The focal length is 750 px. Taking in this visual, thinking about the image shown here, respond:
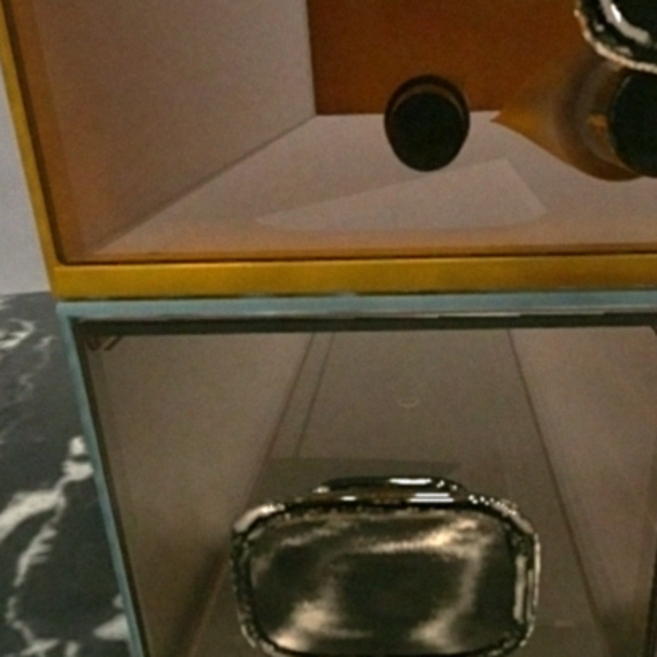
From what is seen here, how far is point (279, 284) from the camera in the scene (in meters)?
0.095

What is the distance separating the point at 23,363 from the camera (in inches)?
11.58

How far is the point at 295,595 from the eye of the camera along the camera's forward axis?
9.5cm

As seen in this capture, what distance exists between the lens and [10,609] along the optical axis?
158 mm

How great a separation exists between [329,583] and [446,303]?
0.039 metres

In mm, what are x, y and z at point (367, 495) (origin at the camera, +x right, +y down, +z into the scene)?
(5, 20, 90)

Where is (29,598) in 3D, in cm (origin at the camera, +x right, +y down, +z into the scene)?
(-6.2, 5.7, 16.1)

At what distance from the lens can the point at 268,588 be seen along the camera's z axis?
0.096 meters

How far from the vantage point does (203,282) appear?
9.6 centimetres

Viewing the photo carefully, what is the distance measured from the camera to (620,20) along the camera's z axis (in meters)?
0.069

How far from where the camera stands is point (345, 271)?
9.4 cm

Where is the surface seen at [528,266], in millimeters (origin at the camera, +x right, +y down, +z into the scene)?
(25, -7, 91)

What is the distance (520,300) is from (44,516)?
14.5 centimetres

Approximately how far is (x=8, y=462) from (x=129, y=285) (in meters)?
0.144

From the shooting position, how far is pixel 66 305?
0.327ft
